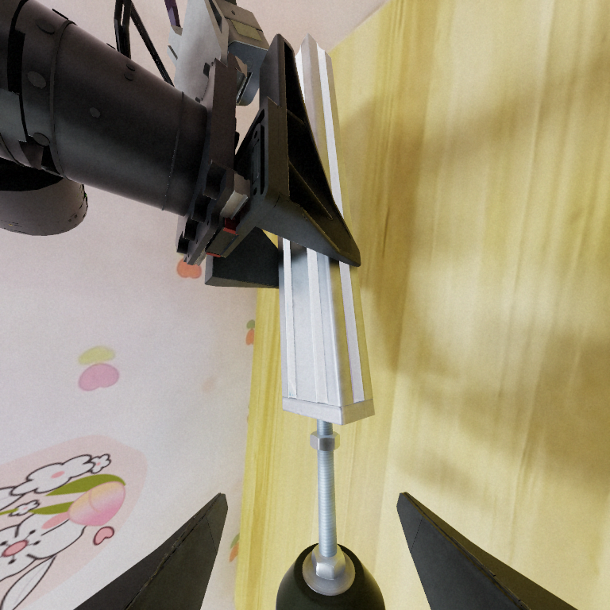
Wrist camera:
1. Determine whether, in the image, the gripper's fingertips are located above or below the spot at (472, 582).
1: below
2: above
2
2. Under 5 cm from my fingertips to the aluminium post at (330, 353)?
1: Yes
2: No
2
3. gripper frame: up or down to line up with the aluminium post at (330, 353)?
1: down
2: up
2
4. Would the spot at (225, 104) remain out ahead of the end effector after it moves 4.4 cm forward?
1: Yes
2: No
1
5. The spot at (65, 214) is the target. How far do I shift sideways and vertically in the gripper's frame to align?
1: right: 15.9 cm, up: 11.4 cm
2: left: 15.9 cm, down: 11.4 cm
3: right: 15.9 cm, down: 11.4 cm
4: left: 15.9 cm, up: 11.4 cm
4
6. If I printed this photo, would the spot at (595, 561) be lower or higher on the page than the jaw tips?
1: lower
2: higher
1
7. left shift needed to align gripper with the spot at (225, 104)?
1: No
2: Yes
2
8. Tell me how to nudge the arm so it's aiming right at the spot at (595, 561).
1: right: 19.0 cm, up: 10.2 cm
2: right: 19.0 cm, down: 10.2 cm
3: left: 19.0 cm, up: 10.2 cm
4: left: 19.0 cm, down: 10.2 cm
2
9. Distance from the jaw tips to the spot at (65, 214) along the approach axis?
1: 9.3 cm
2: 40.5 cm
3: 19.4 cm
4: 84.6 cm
1
